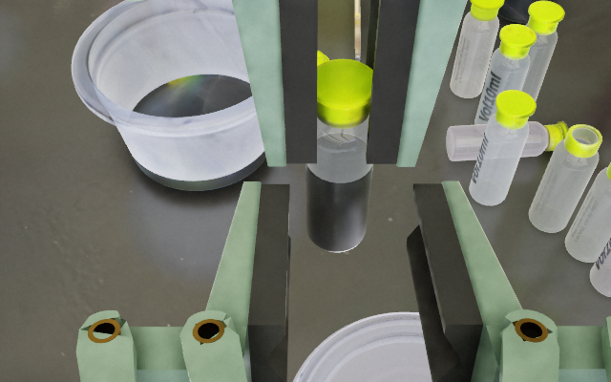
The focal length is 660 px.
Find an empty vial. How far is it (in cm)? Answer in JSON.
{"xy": [498, 157], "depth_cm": 28.9}
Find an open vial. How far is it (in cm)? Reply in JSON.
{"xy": [545, 216], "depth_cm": 29.7}
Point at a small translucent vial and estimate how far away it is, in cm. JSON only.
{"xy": [481, 48], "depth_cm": 33.5}
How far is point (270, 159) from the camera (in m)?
0.161
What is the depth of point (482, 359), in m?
0.133
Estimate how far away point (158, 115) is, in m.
0.343
